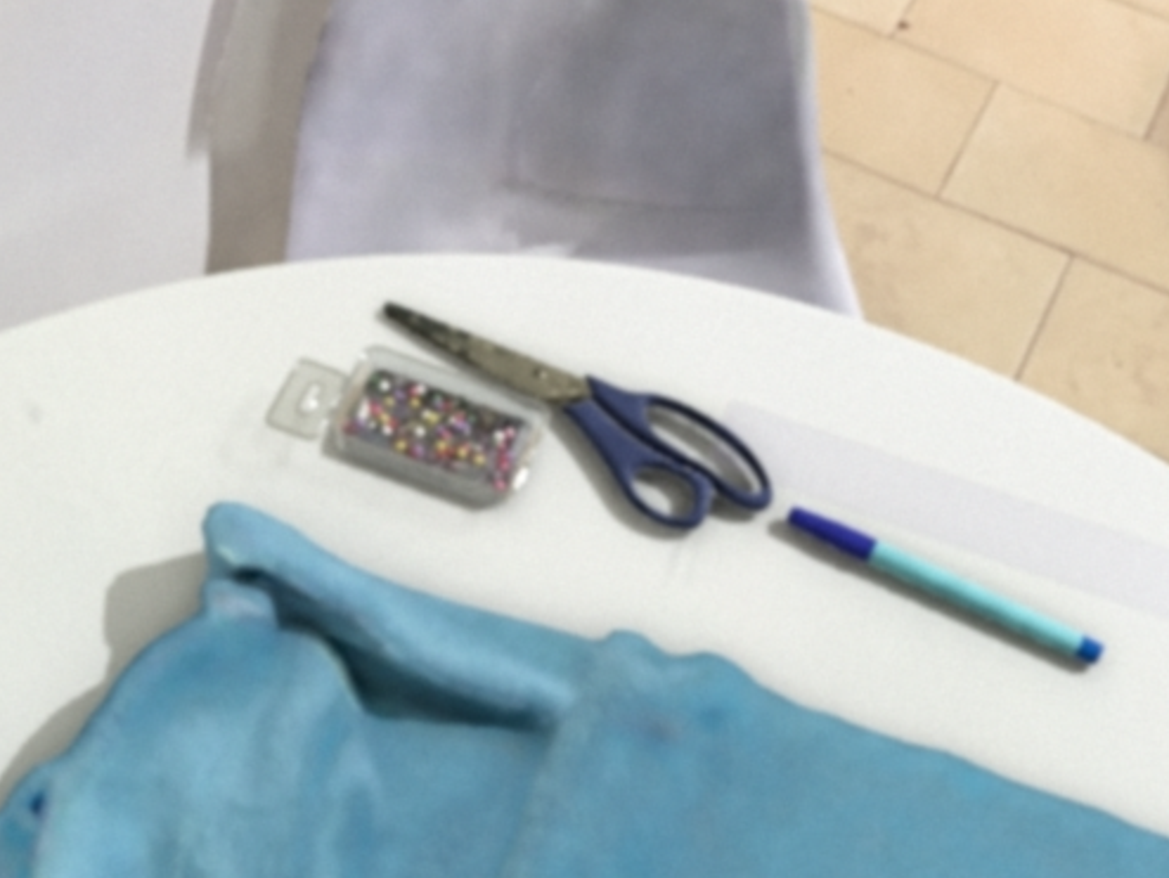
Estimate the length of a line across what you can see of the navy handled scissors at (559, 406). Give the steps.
Actual size ≈ 18.2 cm
Opposite edges: (414, 334), (766, 511)
Size in pixels = √((766 - 414)² + (511 - 334)²) = 394 px
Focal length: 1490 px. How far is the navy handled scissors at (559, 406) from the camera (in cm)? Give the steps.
Depth = focal length × actual size / size in pixels = 1490 × 18.2 / 394 = 68.8 cm
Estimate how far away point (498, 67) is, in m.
1.042
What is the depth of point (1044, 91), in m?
1.860
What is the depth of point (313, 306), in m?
0.709
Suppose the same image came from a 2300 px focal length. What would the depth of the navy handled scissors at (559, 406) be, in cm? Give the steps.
Depth = focal length × actual size / size in pixels = 2300 × 18.2 / 394 = 106.2 cm
